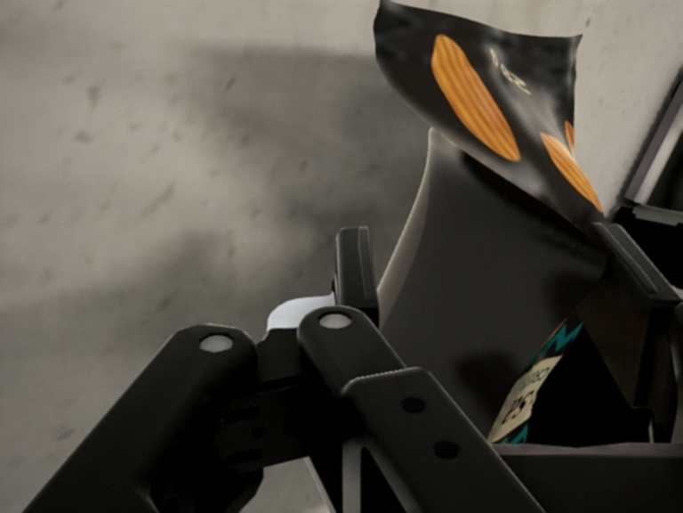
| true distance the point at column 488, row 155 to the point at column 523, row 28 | 132 mm. |
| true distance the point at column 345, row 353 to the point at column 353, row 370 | 5 mm. |
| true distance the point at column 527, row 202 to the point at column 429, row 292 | 33 mm. |
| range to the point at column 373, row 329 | 121 mm. |
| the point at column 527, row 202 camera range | 165 mm. |
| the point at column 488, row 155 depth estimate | 156 mm. |
